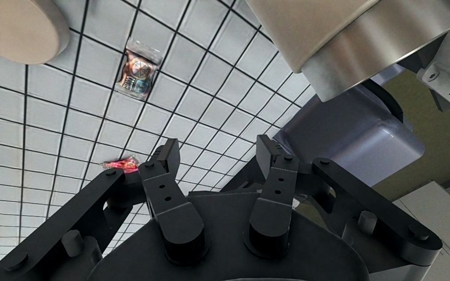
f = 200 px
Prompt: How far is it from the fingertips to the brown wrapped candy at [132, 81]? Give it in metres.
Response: Around 0.143 m

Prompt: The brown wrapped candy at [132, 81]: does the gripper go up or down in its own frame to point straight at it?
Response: Up

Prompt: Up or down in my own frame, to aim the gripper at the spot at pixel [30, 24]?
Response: Up

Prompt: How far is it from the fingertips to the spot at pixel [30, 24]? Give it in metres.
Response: Around 0.182 m

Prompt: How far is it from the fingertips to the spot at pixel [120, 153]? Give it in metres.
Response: Around 0.220 m

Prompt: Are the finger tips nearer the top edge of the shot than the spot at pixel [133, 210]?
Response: Yes

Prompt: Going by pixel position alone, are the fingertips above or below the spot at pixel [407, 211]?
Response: Above

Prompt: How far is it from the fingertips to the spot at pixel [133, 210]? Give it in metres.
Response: Around 0.362 m

